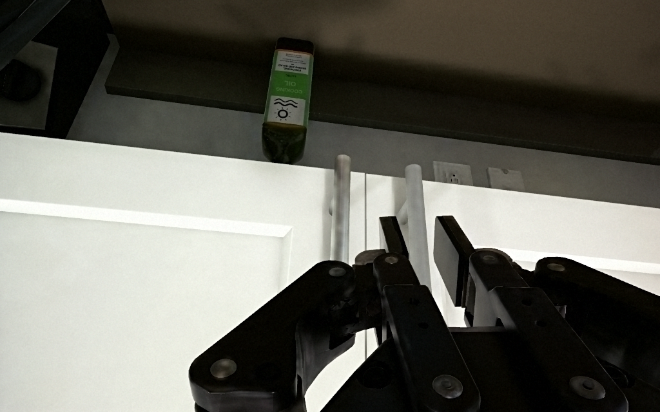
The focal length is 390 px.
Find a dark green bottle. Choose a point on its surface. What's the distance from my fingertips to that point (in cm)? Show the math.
Where the fingertips would meet: at (413, 236), depth ≈ 17.2 cm
Dark green bottle: at (284, 130), depth ≈ 61.7 cm
Ahead = object depth - fingertip depth = 61.7 - 17.2 = 44.5 cm
Right of the fingertips ≈ -11.0 cm
Down from the fingertips ≈ -13.4 cm
Distance = sqrt(ahead^2 + right^2 + down^2) = sqrt(44.5^2 + (-11.0)^2 + (-13.4)^2) = 47.8 cm
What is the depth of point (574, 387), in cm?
7.1
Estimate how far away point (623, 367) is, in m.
0.10
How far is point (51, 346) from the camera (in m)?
0.23
